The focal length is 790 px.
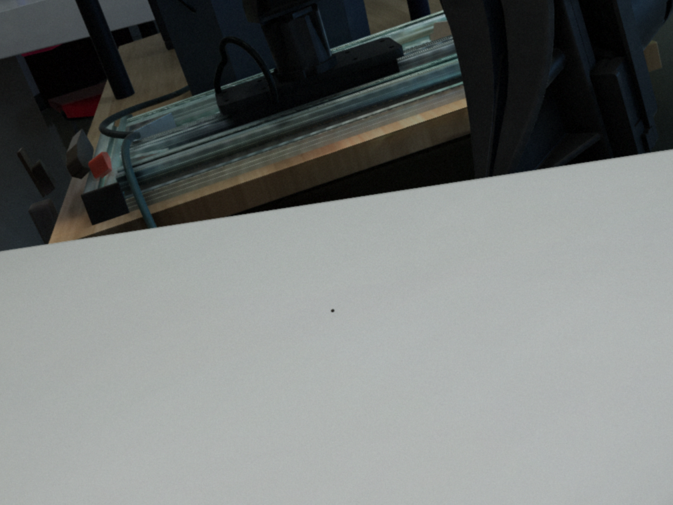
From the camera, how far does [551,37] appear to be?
30.7cm

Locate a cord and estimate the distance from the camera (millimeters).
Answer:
[140, 203], 739 millimeters

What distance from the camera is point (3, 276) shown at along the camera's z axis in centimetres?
34.0

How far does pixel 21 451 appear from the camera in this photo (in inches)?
8.60

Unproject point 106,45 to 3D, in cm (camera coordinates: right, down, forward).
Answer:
(-35.4, -31.8, 121.8)

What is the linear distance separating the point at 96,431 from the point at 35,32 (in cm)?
195.7

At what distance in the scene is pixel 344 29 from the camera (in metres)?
0.990

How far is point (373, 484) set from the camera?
0.170 meters

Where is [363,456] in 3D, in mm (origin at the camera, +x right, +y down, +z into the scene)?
(6, 46, 179)

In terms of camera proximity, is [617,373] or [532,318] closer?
[617,373]

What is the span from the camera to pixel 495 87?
12.94 inches

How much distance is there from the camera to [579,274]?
8.67 inches

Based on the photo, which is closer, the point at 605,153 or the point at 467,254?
the point at 467,254

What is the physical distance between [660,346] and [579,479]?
0.046 m

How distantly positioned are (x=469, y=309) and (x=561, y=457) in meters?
0.064

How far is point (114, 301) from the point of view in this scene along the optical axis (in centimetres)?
28.7

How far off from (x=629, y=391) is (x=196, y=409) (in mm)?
110

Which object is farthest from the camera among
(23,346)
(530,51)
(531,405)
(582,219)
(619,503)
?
(530,51)
